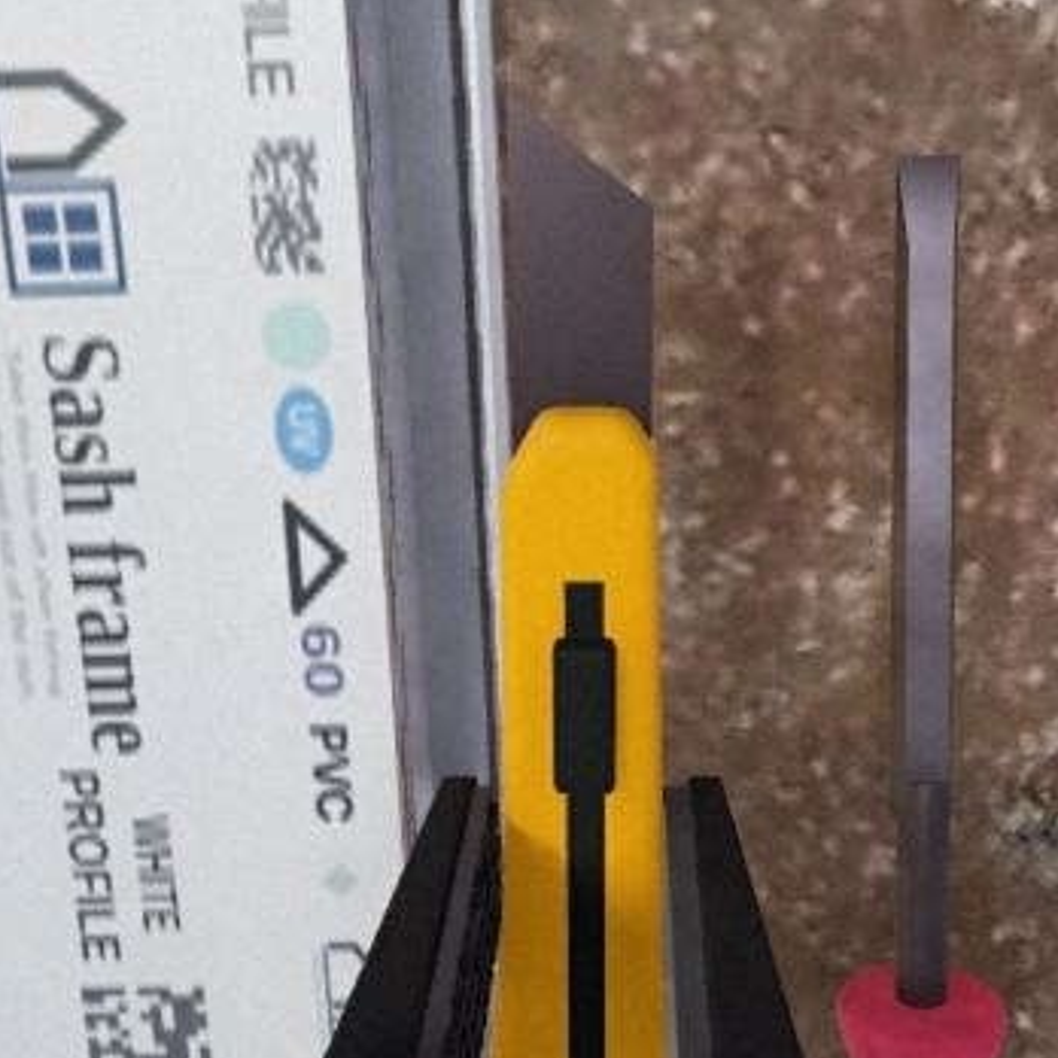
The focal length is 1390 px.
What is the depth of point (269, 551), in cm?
19.8
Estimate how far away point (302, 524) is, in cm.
19.7
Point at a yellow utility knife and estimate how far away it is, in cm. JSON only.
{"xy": [567, 980], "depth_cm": 17.9}
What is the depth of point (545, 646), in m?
0.165
